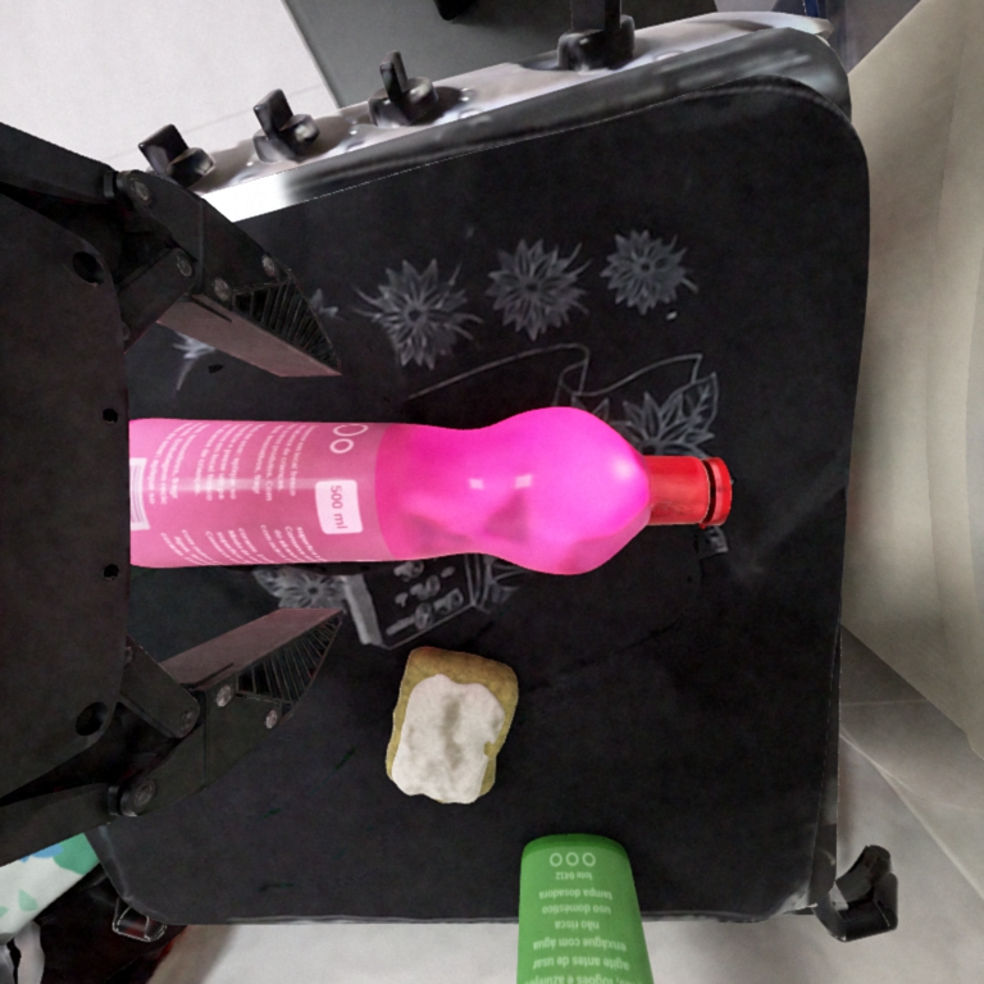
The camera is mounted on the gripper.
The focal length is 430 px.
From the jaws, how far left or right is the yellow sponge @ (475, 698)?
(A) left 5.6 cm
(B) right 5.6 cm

(B)

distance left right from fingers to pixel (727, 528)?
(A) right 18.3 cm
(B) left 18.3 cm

(A)

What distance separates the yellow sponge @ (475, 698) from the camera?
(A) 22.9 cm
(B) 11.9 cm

(A)

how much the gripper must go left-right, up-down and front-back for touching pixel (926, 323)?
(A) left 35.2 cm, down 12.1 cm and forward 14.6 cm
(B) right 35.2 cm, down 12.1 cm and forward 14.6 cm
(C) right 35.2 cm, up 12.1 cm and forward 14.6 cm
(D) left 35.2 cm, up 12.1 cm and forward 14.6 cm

(C)

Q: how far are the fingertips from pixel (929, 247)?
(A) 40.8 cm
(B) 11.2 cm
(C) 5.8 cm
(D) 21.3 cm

(A)

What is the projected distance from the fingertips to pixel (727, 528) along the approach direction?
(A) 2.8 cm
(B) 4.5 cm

(B)

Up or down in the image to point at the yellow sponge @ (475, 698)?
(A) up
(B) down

(B)

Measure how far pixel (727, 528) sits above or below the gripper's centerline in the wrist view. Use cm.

Down 1.3 cm

